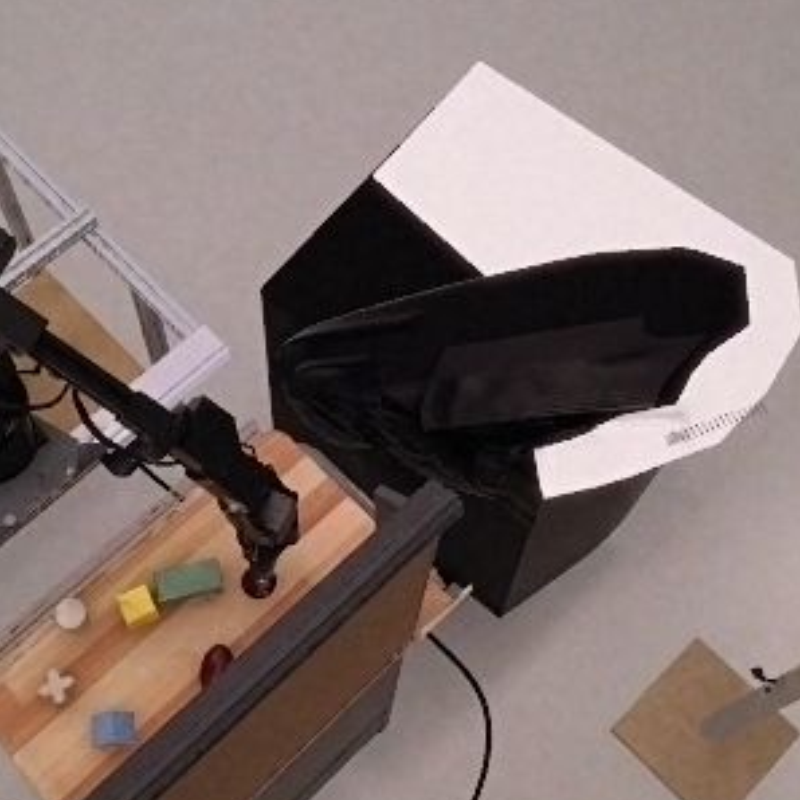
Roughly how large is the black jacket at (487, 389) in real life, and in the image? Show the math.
True size ~ 51.6 cm
Edges: (316, 432), (751, 324)
Size in the image = sqrt((751 - 316)**2 + (432 - 324)**2) = 448 px
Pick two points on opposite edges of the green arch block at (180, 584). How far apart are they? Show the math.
True size ~ 6.3 cm
Edges: (156, 591), (221, 574)
Size in the image = sqrt((221 - 156)**2 + (591 - 574)**2) = 67 px
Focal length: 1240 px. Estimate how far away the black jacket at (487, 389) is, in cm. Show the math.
Distance = focal length * true size / size in the image = 1240 * 51.6 / 448 = 142.8 cm
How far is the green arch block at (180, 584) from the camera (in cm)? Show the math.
Distance = focal length * true size / size in the image = 1240 * 6.3 / 67 = 116.6 cm
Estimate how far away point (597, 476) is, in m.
1.295
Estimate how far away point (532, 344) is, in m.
1.312
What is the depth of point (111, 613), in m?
1.180
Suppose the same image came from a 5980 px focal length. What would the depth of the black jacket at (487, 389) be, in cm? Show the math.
Distance = focal length * true size / size in the image = 5980 * 51.6 / 448 = 688.8 cm
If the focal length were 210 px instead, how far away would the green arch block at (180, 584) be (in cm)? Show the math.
Distance = focal length * true size / size in the image = 210 * 6.3 / 67 = 19.7 cm
